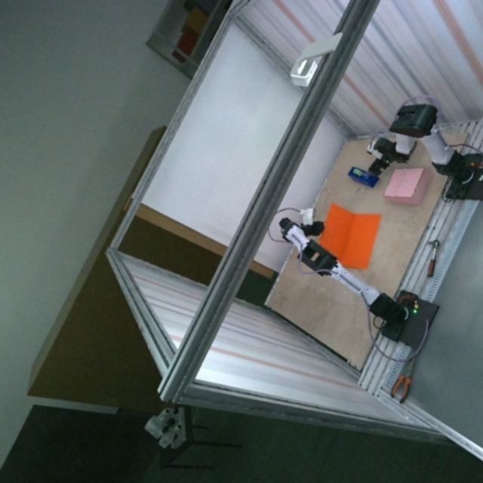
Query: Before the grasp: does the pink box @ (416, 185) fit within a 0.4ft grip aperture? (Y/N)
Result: N.
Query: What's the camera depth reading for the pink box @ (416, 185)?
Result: 4.4ft.
